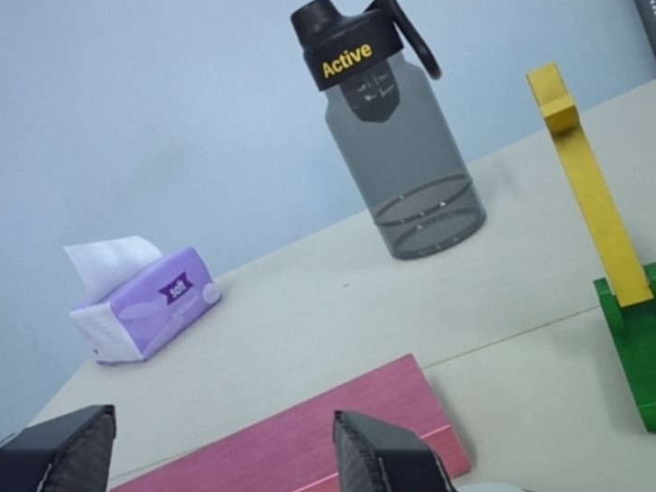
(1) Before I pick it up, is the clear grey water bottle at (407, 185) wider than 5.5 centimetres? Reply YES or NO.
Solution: YES
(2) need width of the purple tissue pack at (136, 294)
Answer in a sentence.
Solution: The width of the purple tissue pack at (136, 294) is about 14.6 centimetres.
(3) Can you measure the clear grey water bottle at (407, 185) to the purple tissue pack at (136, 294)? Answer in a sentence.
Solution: The real-world distance between the clear grey water bottle at (407, 185) and the purple tissue pack at (136, 294) is approximately 26.5 centimetres.
